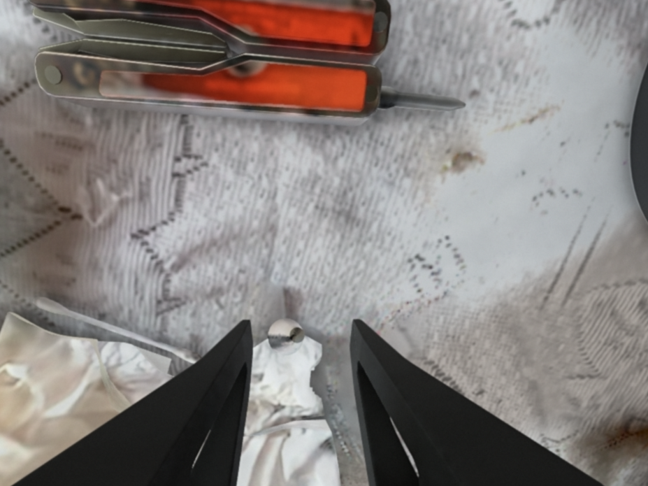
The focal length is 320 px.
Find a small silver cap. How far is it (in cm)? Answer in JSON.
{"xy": [293, 336], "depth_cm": 12.0}
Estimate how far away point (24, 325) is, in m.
0.136
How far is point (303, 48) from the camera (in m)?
0.093
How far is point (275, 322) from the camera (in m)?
0.137
